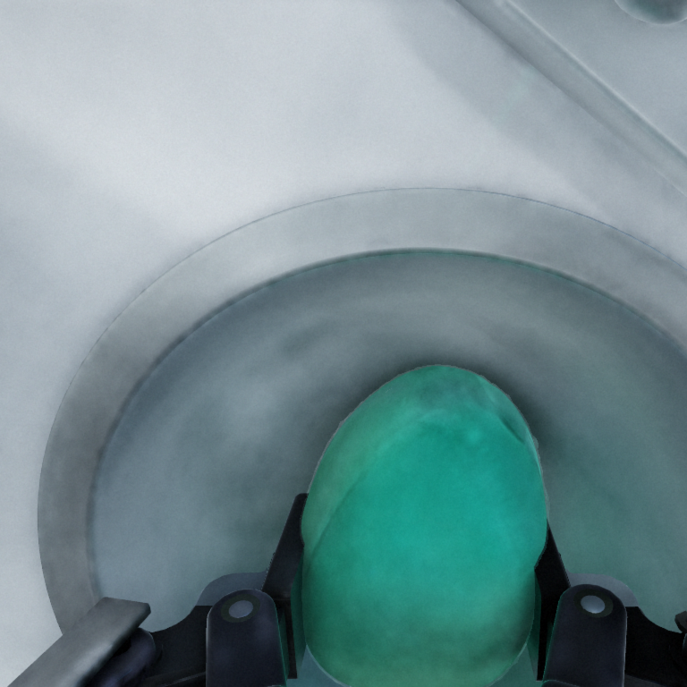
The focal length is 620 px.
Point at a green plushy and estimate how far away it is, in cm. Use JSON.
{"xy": [419, 571], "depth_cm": 11.6}
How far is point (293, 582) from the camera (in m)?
0.121
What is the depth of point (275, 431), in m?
0.180
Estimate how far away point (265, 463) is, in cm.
18.2
